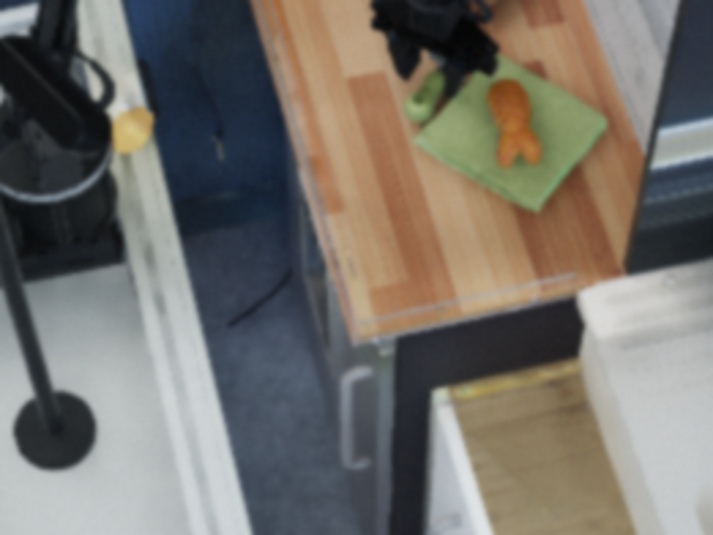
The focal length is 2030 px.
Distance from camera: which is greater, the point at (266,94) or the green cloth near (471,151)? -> the point at (266,94)
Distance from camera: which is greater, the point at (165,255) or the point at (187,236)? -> the point at (187,236)
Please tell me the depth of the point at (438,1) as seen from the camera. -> 145cm
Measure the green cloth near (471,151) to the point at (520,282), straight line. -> 11cm
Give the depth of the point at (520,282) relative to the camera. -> 149cm
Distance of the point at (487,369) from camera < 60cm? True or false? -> false
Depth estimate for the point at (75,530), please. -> 144cm
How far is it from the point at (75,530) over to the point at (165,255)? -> 22cm
